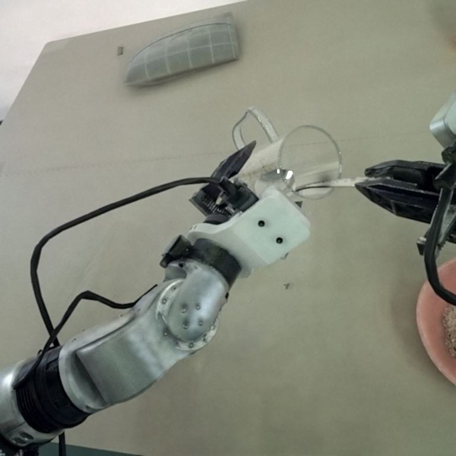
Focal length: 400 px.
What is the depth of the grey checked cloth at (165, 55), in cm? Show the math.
Physical size ≈ 20.5 cm
Opposite edges: (127, 68), (235, 34)
Size in the image = sqrt((235 - 127)^2 + (68 - 34)^2) = 113 px
Depth = focal length * physical size / size in the image = 400 * 20.5 / 113 = 72.6 cm
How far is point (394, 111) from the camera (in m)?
0.55
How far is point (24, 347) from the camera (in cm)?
51.6
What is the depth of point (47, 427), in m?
0.29
